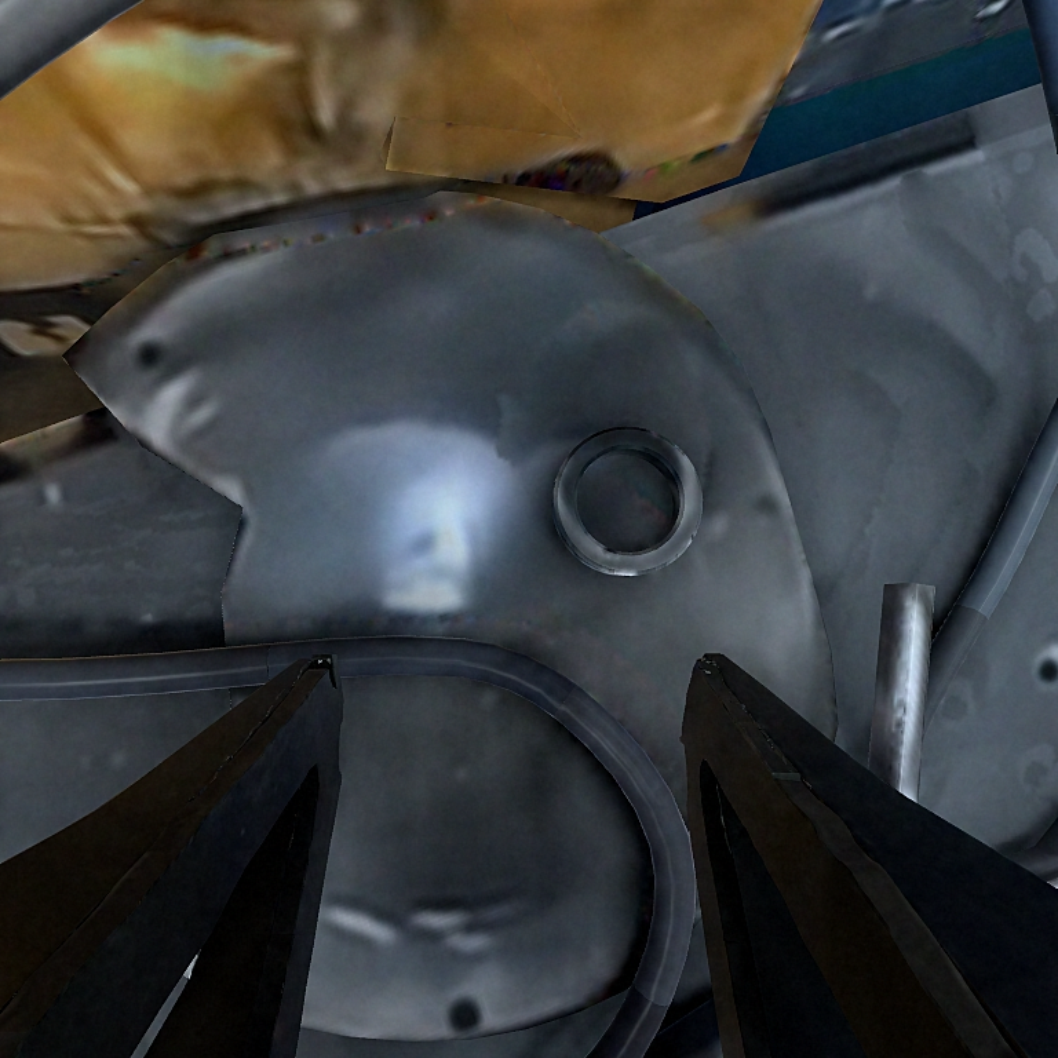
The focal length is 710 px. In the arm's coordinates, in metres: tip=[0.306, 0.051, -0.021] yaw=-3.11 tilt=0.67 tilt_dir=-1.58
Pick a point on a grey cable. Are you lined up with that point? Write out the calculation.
Grey cable: pixel (1031, 511)
Spot straight below the gripper: (510, 661)
Offset right in the image ≈ 0.123 m
Offset up in the image ≈ 0.033 m
Image right, in the arm's axes = (cos(yaw), sin(yaw)) = (cos(-3.11), sin(-3.11)) = (-1.000, -0.032)
Image up, in the arm's axes = (-sin(yaw), cos(yaw)) = (0.032, -1.000)
Move = offset right × image right + offset up × image up = 0.123 × (-1.000, -0.032) + 0.033 × (0.032, -1.000) = (-0.122, -0.037) m
New position = tip + move = (0.306, 0.051) + (-0.122, -0.037) = (0.184, 0.014) m
Length of the move = √((-0.122)² + (-0.037)²) = 0.127 m
Lined up (within 0.02 m)? 0.127 ≥ 0.02, so no
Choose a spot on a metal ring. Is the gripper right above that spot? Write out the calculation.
Metal ring: pixel (602, 445)
Spot straight below the gripper: (510, 661)
Offset right in the image ≈ 0.019 m
Offset up in the image ≈ 0.044 m
Image right, in the arm's axes = (cos(yaw), sin(yaw)) = (cos(-3.11), sin(-3.11)) = (-1.000, -0.032)
Image up, in the arm's axes = (-sin(yaw), cos(yaw)) = (0.032, -1.000)
Move = offset right × image right + offset up × image up = 0.019 × (-1.000, -0.032) + 0.044 × (0.032, -1.000) = (-0.018, -0.045) m
New position = tip + move = (0.306, 0.051) + (-0.018, -0.045) = (0.288, 0.006) m
Length of the move = √((-0.018)² + (-0.045)²) = 0.048 m
Lined up (within 0.02 m)? 0.048 ≥ 0.02, so no
